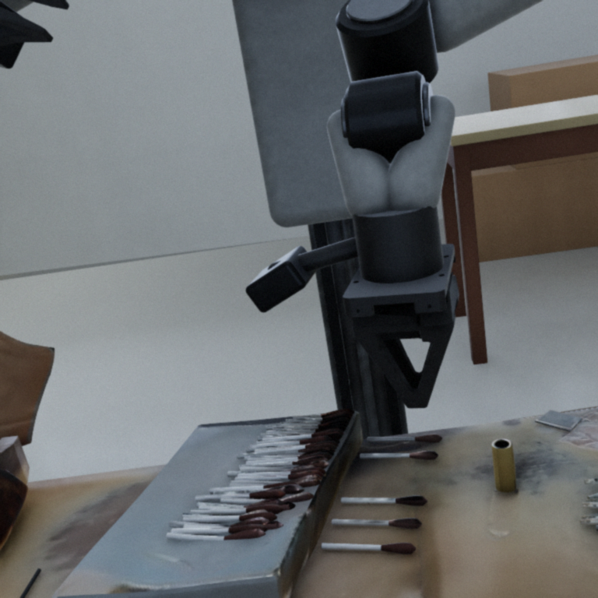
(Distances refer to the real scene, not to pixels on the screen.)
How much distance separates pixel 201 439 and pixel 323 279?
0.498 metres

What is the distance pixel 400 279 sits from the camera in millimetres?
468

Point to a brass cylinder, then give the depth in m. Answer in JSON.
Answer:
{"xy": [507, 465], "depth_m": 0.453}

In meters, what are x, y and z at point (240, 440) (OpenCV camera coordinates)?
(-0.044, 0.105, 0.534)

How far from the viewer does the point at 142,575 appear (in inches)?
15.86

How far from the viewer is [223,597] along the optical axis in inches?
15.12

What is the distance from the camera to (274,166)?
850 millimetres

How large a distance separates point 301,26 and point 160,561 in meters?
0.599

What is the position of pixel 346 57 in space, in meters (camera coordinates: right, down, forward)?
(0.033, -0.168, 0.500)

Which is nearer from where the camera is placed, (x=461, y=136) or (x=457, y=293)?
(x=457, y=293)

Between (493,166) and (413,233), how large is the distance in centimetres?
175.5

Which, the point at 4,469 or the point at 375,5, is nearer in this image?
the point at 375,5

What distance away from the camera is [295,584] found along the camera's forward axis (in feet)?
1.330

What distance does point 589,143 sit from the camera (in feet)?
6.786

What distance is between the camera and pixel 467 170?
2112 millimetres

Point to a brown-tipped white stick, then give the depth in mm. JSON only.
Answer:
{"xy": [279, 494], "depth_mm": 449}

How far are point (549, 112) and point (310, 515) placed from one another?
2076mm

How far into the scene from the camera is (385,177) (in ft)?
1.526
